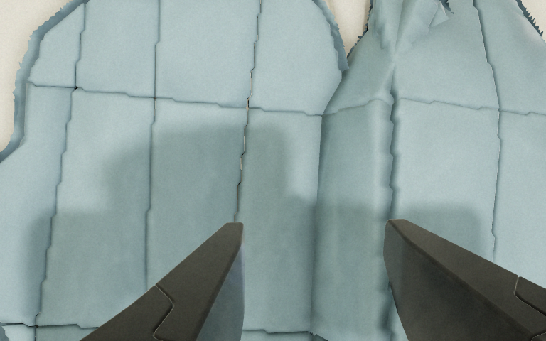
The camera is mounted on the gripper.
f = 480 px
The camera sees the surface at column 191, row 285 at a depth of 2.9 inches.
Of the surface at column 321, row 121 and the surface at column 482, row 135, the camera is farther from the surface at column 321, row 121.
The picture puts the surface at column 469, row 111 at a depth of 8.9 inches.
The picture puts the surface at column 29, row 304 at a depth of 9.1 inches.
The surface at column 345, row 186 has a depth from the camera of 9.5 inches.
